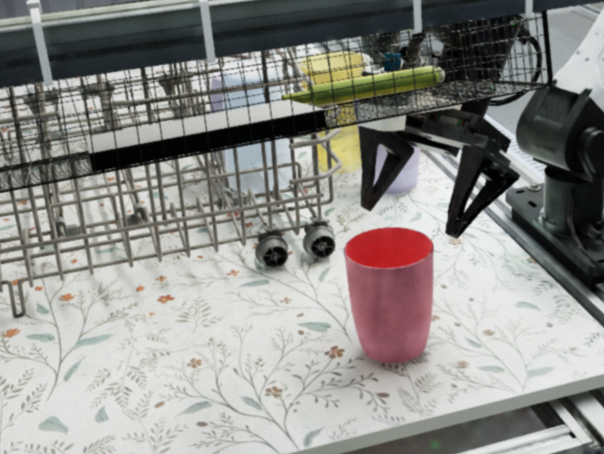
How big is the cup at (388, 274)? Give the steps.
True size ≈ 12.1 cm
Endpoints: (388, 227), (388, 363)
Apparent size = 363 - 227 = 136 px
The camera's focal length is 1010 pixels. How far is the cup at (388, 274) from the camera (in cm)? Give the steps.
Depth = focal length × true size / apparent size = 1010 × 12.1 / 136 = 89.9 cm
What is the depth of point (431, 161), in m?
1.312
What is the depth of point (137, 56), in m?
0.551
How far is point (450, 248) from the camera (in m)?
1.093
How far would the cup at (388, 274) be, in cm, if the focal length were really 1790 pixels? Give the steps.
Depth = focal length × true size / apparent size = 1790 × 12.1 / 136 = 159.3 cm
